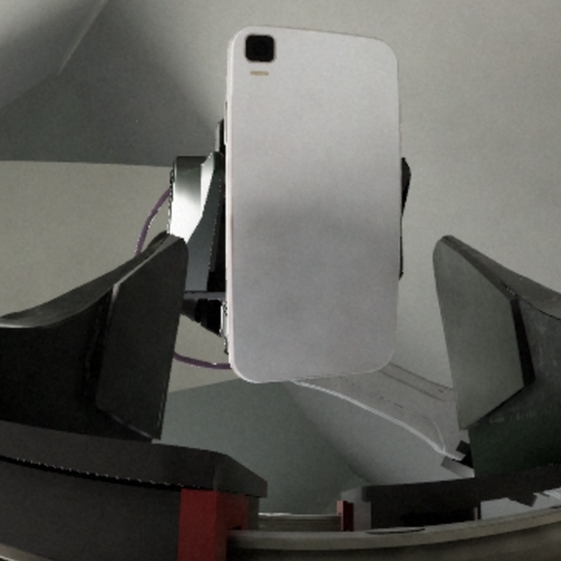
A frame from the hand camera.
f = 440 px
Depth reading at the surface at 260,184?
0.171 m

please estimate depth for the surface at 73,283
0.665 m

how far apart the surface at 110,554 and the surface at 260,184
0.154 m

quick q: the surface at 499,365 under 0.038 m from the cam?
no

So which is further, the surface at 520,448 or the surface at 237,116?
the surface at 237,116

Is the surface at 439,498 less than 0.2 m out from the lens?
yes

